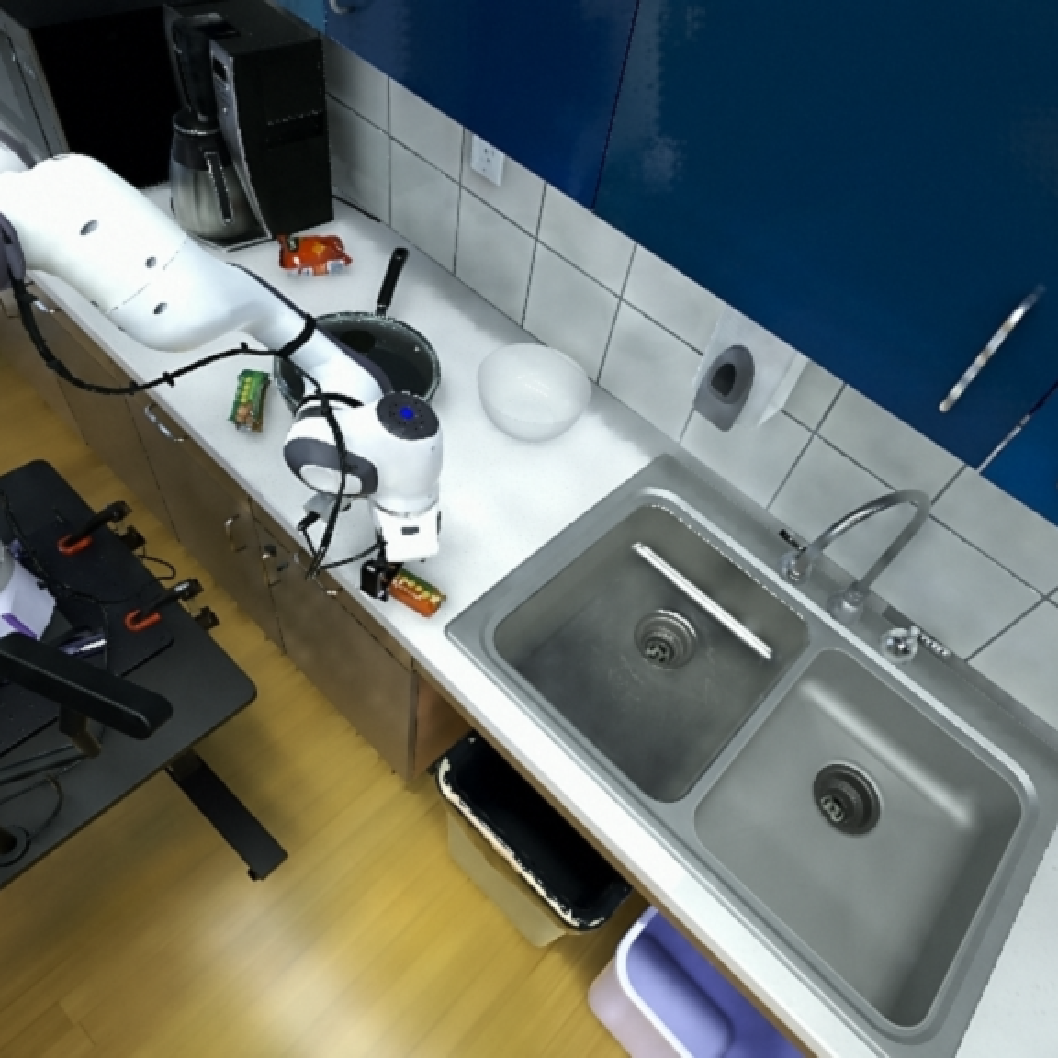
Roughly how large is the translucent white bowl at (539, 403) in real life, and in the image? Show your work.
Physical span ≈ 20.0 cm
Opposite edges: (479, 393), (591, 393)
Span in pixels = 591 - 479 = 112 px
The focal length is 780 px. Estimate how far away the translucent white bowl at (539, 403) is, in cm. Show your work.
Distance = focal length · physical span / span in pixels = 780 · 20.0 / 112 = 139.3 cm
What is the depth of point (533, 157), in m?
0.823
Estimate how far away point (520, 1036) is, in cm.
158.2
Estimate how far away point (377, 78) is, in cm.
145.9
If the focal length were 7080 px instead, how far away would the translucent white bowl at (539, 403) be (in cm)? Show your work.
Distance = focal length · physical span / span in pixels = 7080 · 20.0 / 112 = 1264.3 cm
